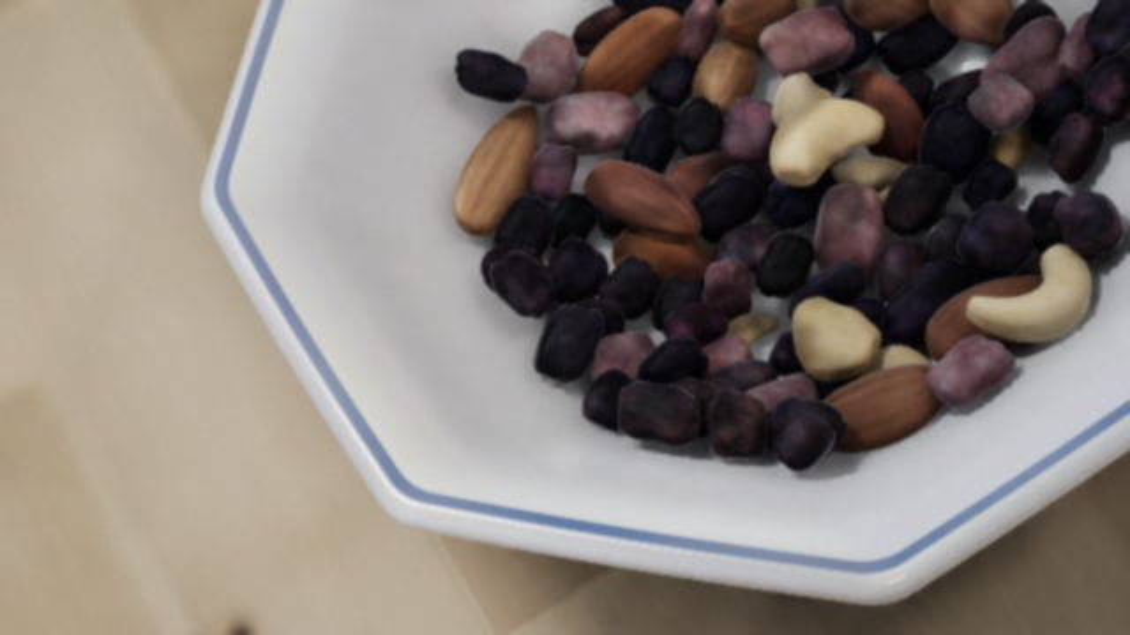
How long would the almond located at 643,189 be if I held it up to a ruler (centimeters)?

2.0

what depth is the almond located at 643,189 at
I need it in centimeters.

36.7

